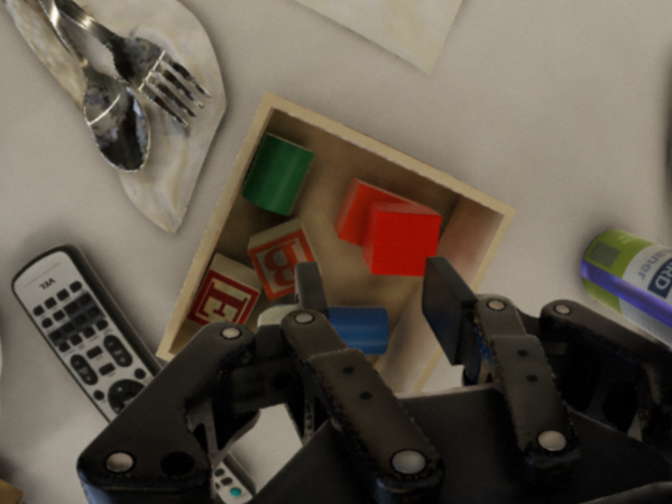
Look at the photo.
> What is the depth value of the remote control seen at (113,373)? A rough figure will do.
Approximately 11 inches
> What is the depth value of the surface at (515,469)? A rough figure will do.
Approximately 3 inches
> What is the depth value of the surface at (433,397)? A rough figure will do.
Approximately 4 inches
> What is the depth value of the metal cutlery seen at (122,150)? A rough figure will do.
Approximately 10 inches
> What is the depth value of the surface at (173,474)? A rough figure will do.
Approximately 3 inches
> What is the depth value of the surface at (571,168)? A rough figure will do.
Approximately 11 inches
